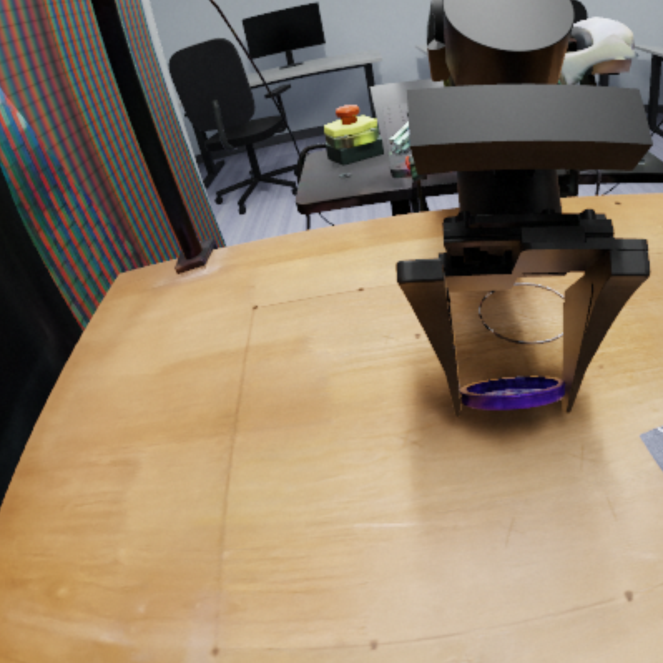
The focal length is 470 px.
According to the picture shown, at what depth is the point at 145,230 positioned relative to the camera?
1138 mm

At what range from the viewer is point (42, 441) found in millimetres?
365

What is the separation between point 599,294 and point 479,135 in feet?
0.33

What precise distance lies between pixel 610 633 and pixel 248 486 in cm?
23.1

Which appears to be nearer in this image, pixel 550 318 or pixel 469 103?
pixel 469 103

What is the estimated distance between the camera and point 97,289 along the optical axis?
908 millimetres

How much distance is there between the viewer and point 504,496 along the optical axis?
241 mm

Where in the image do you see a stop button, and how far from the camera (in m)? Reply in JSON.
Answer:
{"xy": [358, 145], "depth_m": 0.728}

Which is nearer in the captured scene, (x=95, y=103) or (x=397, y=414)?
(x=397, y=414)

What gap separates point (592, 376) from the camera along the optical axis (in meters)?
0.29

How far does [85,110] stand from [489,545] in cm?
113.1

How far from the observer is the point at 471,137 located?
0.15 metres

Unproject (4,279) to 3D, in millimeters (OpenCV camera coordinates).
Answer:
(-456, -77, 536)

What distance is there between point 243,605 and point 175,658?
5.3 centimetres

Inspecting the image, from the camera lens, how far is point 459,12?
0.522ft

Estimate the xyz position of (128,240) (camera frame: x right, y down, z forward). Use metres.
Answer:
(-0.496, -0.225, 1.053)

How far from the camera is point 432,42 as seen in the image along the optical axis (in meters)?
0.24

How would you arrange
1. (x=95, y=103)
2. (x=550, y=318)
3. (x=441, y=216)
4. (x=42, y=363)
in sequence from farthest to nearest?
(x=95, y=103) > (x=42, y=363) > (x=441, y=216) > (x=550, y=318)
